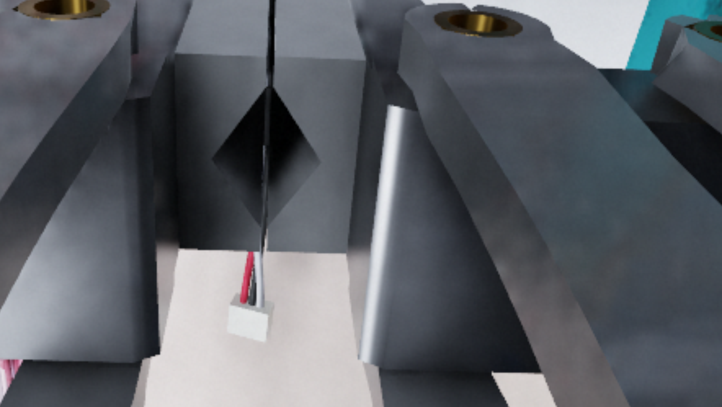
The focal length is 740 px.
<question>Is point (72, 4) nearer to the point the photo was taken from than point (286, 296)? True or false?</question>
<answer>true</answer>
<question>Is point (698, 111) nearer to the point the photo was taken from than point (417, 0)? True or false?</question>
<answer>true</answer>
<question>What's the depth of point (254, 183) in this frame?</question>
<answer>7.2 centimetres</answer>
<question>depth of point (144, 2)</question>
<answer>6.7 centimetres</answer>
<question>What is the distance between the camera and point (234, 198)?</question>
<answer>6.6 centimetres</answer>
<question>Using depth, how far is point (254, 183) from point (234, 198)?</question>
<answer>0.6 centimetres</answer>
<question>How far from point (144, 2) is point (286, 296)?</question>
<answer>8.8 centimetres</answer>
